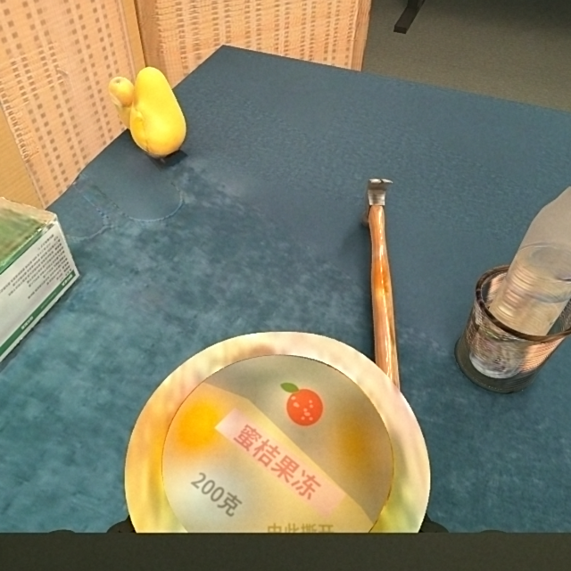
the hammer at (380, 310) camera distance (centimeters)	53
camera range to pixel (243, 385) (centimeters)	17
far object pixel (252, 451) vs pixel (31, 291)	pixel (31, 291)
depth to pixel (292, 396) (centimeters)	17
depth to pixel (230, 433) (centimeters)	16
